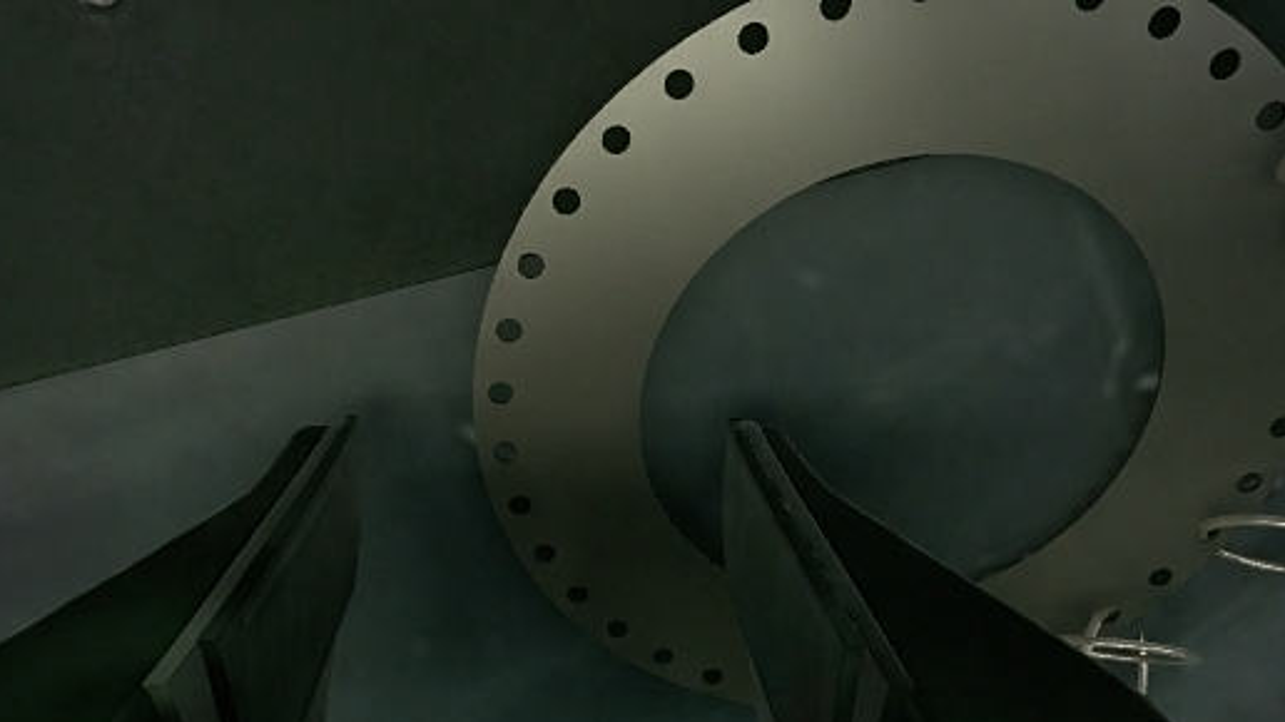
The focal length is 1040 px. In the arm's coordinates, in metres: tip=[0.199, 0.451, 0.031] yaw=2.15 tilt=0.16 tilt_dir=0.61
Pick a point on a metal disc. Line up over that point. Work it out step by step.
Metal disc: at (648, 240)
Going straight down, the gripper lands at: (545, 465)
Offset right in the image ≈ 0.016 m
Offset up in the image ≈ 0.041 m
Image right, in the arm's axes = (cos(yaw), sin(yaw)) = (cos(2.15), sin(2.15)) = (-0.547, 0.837)
Image up, in the arm's axes = (-sin(yaw), cos(yaw)) = (-0.837, -0.547)
Move = offset right × image right + offset up × image up = 0.016 × (-0.547, 0.837) + 0.041 × (-0.837, -0.547) = (-0.043, -0.009) m
New position = tip + move = (0.199, 0.451) + (-0.043, -0.009) = (0.156, 0.442) m
Length of the move = √((-0.043)² + (-0.009)²) = 0.044 m
Lined up before moving (within 0.02 m)? 0.044 ≥ 0.02, so no
